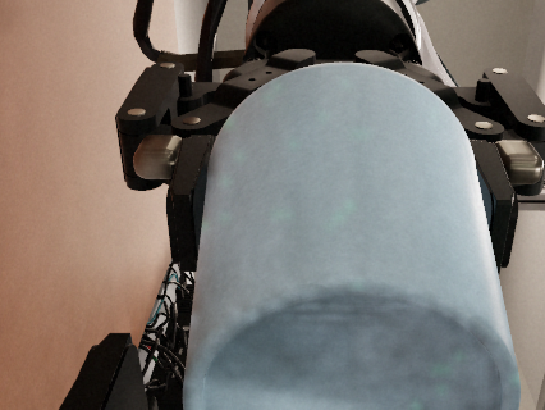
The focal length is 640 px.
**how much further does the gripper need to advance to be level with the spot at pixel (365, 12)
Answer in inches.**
6.0 in.

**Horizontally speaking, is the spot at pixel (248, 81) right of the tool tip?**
No.

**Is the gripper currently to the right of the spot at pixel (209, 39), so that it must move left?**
Yes.

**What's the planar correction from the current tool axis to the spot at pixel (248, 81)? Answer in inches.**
Left by 1.4 in, then up by 0.7 in.

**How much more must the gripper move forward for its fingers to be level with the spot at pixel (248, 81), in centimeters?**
10.2 cm.

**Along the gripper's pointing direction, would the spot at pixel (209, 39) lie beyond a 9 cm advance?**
Yes.

